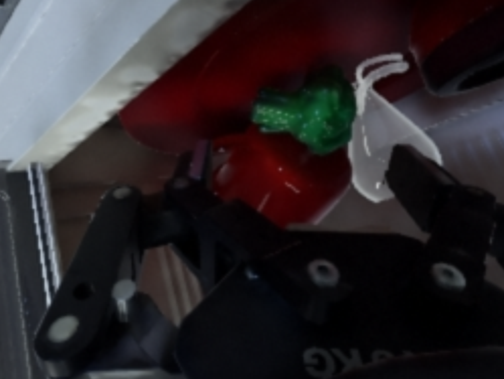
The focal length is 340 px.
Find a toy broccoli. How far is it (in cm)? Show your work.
Position in the image: (324, 132)
Endpoints: (266, 131), (353, 95)
Size in pixels = sqrt((353 - 266)^2 + (131 - 95)^2) = 94 px
Real size ≈ 5.4 cm
Distance from the camera = focal length * real size / size in pixels = 340 * 5.4 / 94 = 19.5 cm
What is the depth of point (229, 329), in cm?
6.7
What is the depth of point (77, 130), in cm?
12.7
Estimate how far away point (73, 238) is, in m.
0.19
